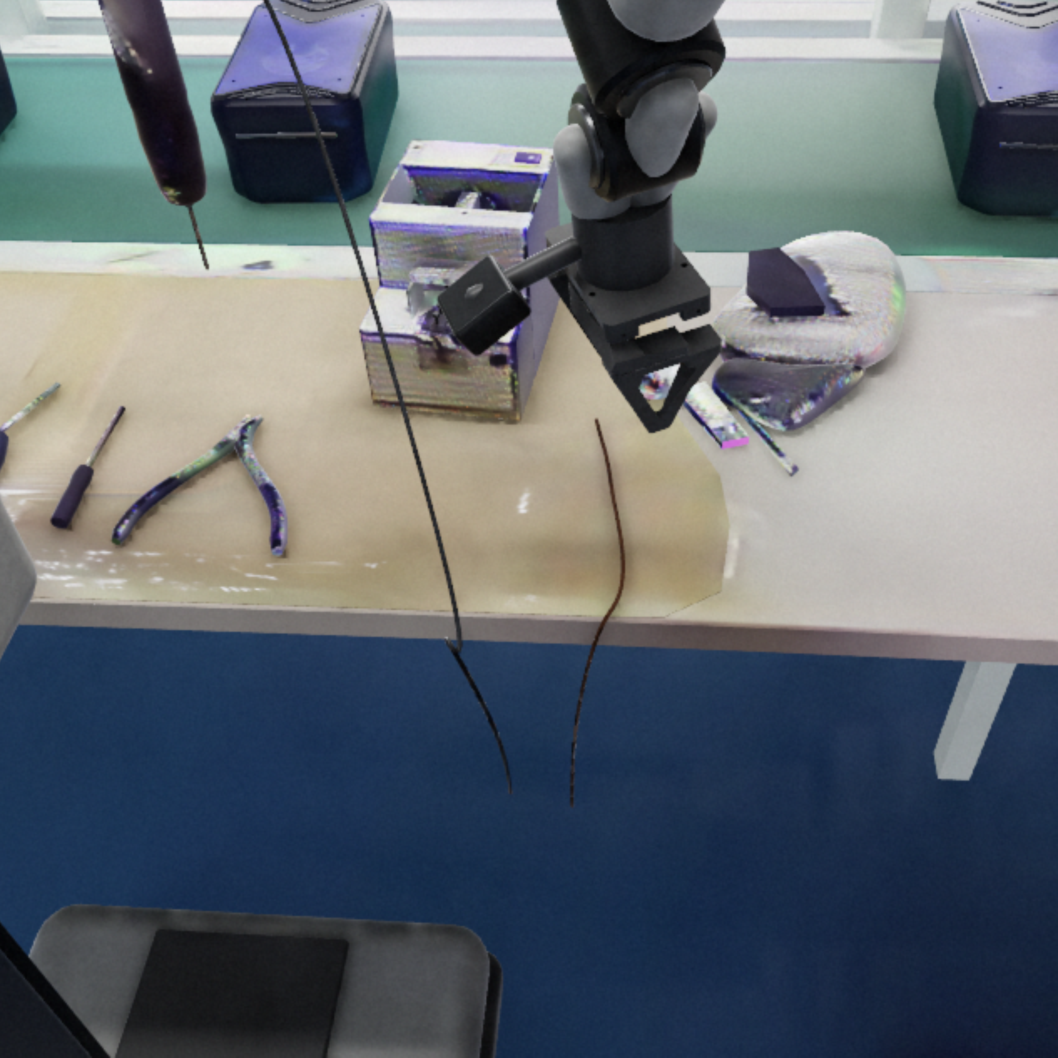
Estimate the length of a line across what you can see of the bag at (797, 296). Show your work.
True span ≈ 13.8 cm
Opposite edges: (735, 294), (905, 301)
Apparent span = √((905 − 735)² + (301 − 294)²) = 170 px
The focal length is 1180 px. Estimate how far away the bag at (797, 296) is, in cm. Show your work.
Distance = focal length × true span ÷ apparent span = 1180 × 13.8 ÷ 170 = 95.8 cm
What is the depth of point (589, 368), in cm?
93.4
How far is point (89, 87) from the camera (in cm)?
130.1
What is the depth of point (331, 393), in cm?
92.0
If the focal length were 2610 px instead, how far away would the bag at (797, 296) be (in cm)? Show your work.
Distance = focal length × true span ÷ apparent span = 2610 × 13.8 ÷ 170 = 211.9 cm
